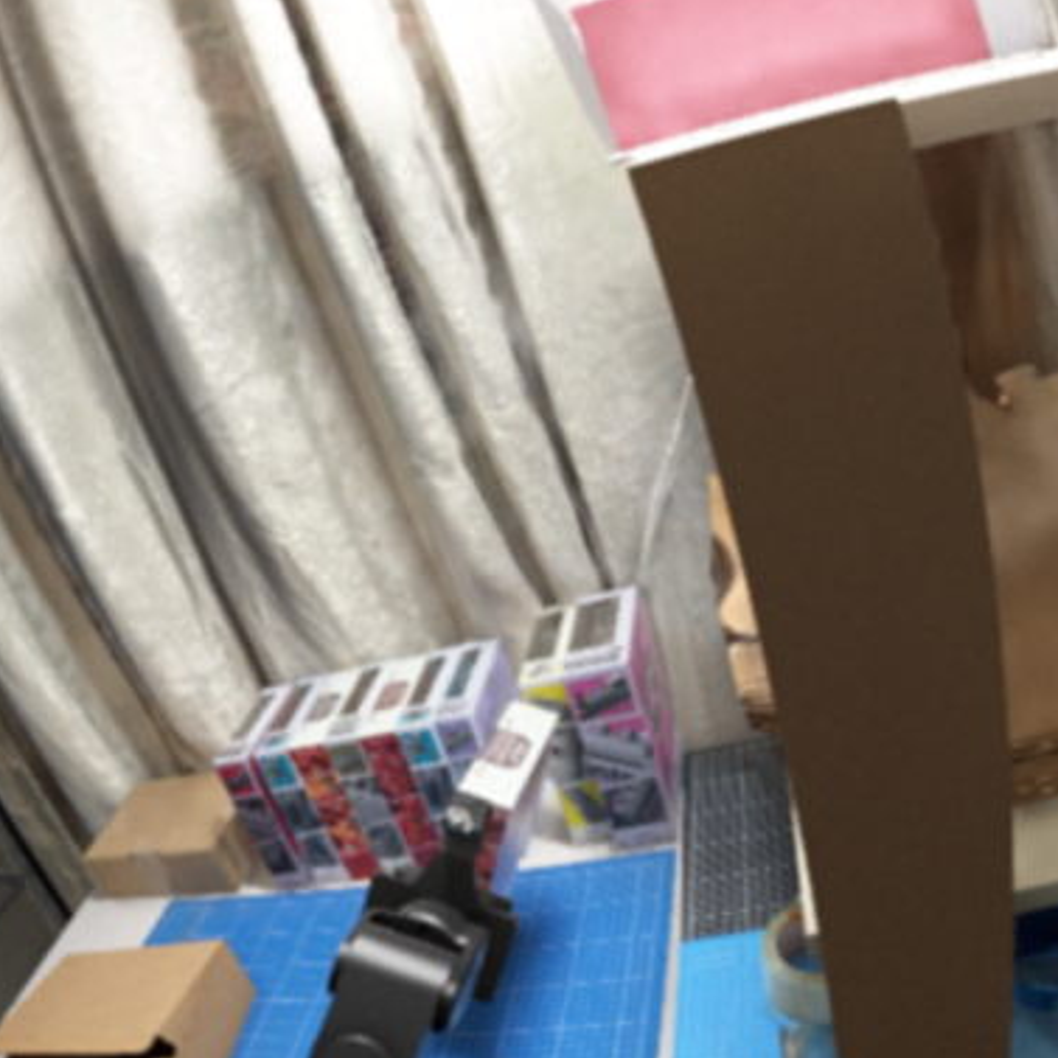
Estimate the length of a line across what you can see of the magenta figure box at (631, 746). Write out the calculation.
True span ~ 25.3 cm
Edge pixels: (589, 597), (659, 844)
Span in pixels = sqrt((659 - 589)**2 + (844 - 597)**2) = 257 px
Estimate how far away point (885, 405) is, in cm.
28.7
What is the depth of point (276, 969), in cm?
96.5
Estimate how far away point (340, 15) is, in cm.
78.3
